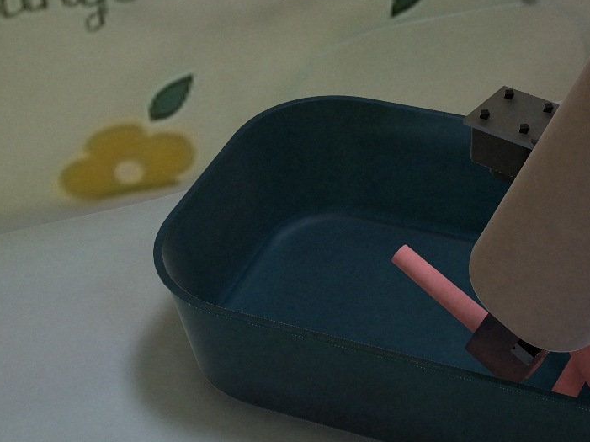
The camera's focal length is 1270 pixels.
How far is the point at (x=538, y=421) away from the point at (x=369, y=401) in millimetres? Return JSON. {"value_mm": 68}
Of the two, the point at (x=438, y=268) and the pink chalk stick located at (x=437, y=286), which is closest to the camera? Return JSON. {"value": "pink chalk stick located at (x=437, y=286)"}
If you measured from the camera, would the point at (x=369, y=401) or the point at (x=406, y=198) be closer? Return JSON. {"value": "point at (x=369, y=401)"}
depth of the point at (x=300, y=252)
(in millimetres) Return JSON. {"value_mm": 615}
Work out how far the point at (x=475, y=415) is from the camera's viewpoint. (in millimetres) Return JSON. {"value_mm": 475}
